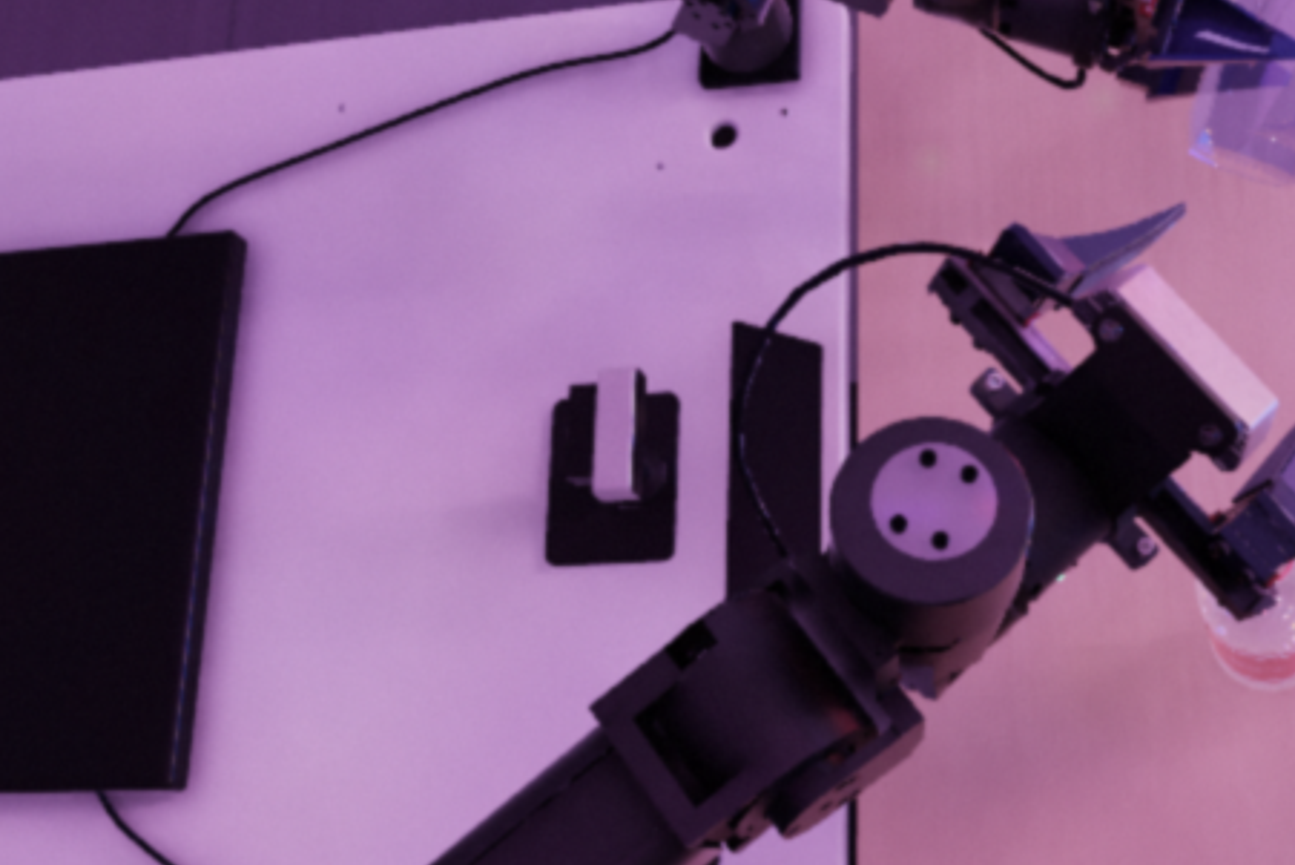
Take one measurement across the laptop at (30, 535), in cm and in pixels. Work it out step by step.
True span ≈ 37.7 cm
Endpoints: (2, 795), (63, 247)
Span in pixels = √((63 - 2)² + (795 - 247)²) = 551 px
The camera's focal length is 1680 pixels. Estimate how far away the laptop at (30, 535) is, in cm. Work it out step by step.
Depth = focal length · true span / span in pixels = 1680 · 37.7 / 551 = 114.9 cm
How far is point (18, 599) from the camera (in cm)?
110.6
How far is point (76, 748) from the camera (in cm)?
106.7
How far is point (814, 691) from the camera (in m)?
0.55
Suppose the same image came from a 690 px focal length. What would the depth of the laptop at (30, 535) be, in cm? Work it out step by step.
Depth = focal length · true span / span in pixels = 690 · 37.7 / 551 = 47.2 cm
